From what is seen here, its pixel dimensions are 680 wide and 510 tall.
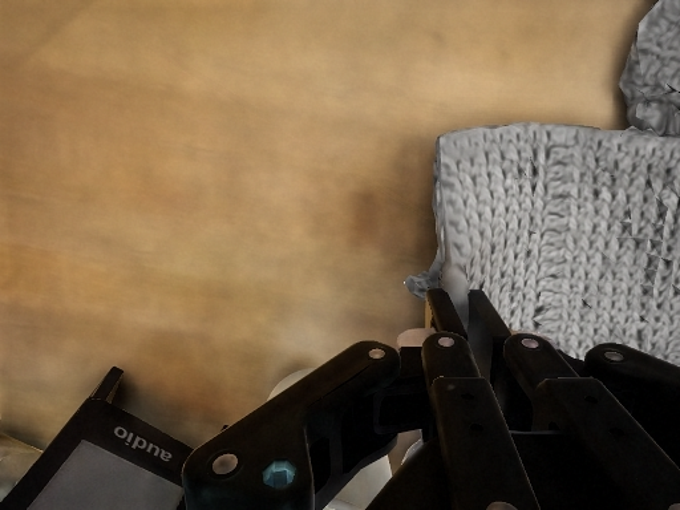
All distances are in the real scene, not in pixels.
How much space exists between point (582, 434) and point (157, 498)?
0.17m

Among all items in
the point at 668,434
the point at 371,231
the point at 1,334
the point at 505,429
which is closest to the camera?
the point at 505,429

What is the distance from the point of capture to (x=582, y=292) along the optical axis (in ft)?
0.65

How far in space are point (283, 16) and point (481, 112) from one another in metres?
0.08

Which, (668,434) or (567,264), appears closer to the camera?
(668,434)

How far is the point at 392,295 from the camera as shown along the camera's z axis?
0.687 ft

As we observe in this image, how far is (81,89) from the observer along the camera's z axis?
0.19 m

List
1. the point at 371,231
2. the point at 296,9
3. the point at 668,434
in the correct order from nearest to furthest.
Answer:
the point at 668,434 → the point at 296,9 → the point at 371,231

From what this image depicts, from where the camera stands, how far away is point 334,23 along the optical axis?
0.18 m

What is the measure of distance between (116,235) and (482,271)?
0.16m

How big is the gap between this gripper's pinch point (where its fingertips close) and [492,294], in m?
0.03

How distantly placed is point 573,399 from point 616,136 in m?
0.13

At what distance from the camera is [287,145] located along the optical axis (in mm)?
193

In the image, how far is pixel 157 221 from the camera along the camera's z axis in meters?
0.20

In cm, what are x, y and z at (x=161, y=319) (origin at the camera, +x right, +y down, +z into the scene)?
(-8.3, 3.0, 21.9)

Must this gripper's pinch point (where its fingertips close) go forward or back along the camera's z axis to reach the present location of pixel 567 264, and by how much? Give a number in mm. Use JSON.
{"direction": "forward", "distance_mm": 27}

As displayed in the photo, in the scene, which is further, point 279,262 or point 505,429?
point 279,262

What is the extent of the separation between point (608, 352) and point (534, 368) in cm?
2.2

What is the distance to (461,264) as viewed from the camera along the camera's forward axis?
163mm

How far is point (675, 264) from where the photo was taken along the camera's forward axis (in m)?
0.19

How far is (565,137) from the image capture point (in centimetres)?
17.9

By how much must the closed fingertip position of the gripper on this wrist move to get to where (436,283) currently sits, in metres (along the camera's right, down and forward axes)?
(-0.005, -0.010, 0.002)

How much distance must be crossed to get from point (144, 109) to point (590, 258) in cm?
19.1

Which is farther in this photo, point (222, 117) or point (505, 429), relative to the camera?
point (222, 117)

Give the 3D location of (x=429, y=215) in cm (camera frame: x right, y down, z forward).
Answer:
(3.8, -1.6, 19.8)

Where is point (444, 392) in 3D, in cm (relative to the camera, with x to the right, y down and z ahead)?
(2.1, 2.7, 9.4)

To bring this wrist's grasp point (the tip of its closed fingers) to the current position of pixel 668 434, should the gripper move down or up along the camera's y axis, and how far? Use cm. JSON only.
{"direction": "down", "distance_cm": 2.2}
